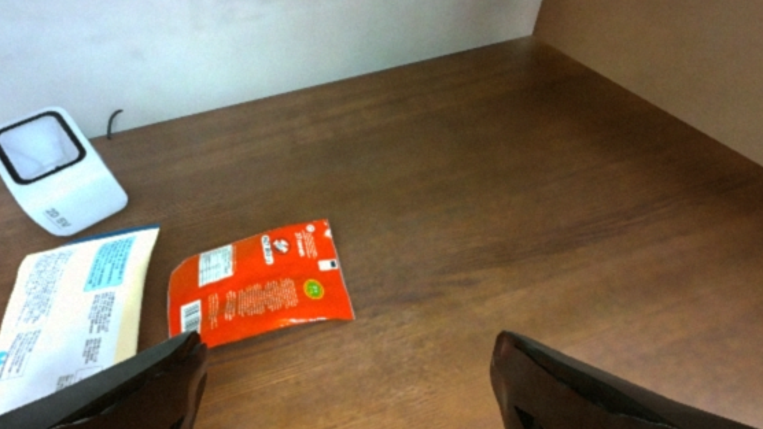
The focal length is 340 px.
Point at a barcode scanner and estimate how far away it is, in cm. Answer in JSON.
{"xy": [65, 199], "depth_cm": 36.0}
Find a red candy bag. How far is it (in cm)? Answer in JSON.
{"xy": [277, 272], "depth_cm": 31.4}
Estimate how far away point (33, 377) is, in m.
0.256
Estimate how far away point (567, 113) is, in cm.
46.1
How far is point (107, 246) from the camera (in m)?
0.338
